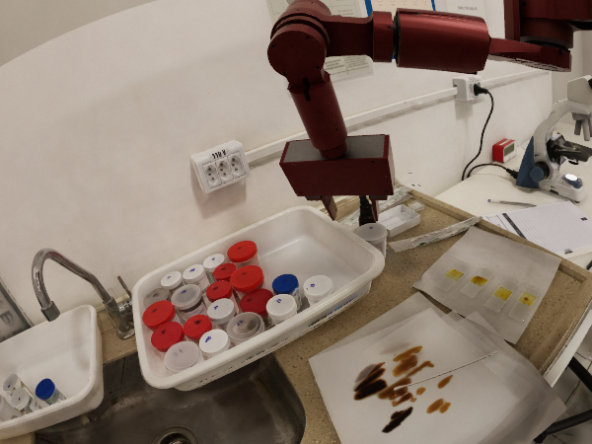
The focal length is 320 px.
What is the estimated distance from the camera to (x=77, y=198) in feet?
1.539

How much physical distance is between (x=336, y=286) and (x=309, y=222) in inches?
6.53

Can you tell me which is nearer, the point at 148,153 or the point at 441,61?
the point at 441,61

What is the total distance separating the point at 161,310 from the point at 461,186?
851 mm

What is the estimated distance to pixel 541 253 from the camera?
435 mm

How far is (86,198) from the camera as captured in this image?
1.566 ft

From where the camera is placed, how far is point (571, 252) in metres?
0.526

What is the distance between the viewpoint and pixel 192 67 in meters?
0.486

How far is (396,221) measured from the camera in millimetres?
641

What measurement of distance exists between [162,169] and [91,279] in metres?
0.226

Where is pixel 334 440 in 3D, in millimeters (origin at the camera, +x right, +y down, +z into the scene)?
(43, 246, 303)

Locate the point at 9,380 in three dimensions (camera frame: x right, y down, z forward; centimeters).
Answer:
(-51.1, 28.5, 36.2)

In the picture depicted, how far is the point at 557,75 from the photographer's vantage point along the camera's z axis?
1105 mm

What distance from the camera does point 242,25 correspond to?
1.619ft

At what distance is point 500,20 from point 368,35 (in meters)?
0.943

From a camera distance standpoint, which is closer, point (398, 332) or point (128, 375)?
point (398, 332)

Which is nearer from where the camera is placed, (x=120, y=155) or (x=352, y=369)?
(x=352, y=369)
